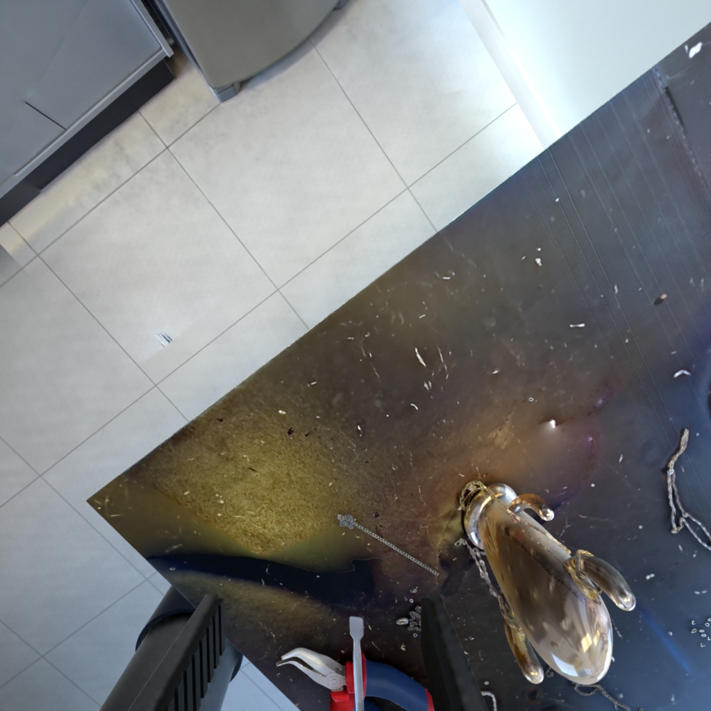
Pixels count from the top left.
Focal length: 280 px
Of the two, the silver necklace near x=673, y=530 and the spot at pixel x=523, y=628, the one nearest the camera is the spot at pixel x=523, y=628.
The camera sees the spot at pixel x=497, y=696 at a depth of 11 inches.
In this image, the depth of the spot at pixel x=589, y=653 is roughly 6 inches.
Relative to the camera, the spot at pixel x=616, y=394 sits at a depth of 10 inches.
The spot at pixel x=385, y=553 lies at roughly 10 inches from the camera.
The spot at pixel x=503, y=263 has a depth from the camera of 9 inches.
